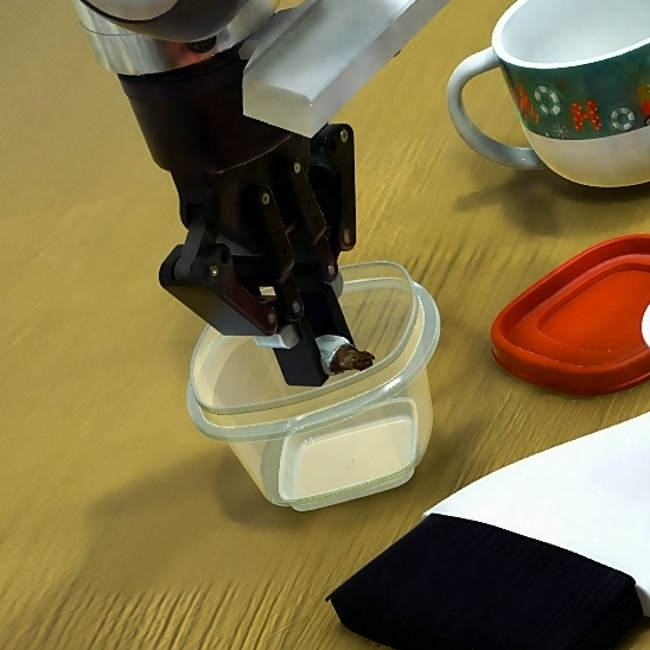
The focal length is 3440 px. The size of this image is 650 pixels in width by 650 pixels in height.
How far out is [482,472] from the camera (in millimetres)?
1596

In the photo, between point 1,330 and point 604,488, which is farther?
point 1,330

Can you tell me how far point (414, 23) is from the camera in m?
1.50

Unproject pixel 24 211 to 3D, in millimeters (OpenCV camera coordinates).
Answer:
(-175, -66, 2008)

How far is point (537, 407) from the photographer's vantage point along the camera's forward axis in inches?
64.14

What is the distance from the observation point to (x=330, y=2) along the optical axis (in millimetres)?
1491

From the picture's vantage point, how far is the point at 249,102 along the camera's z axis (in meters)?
1.46

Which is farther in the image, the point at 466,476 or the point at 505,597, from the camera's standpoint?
the point at 466,476

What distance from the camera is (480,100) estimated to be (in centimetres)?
193.2

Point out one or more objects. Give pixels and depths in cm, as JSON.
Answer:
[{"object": "white brush", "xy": [615, 542], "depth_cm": 145.8}]

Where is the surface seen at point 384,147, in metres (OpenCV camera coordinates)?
(0.033, -0.099, 1.921)

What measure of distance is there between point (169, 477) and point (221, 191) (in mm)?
208

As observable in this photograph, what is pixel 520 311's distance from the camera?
66.73 inches

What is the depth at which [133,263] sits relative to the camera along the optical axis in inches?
74.90

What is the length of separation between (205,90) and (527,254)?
30.7 cm

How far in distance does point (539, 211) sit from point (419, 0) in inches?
12.43

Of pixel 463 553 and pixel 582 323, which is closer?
pixel 463 553

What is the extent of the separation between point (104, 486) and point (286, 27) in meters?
0.32
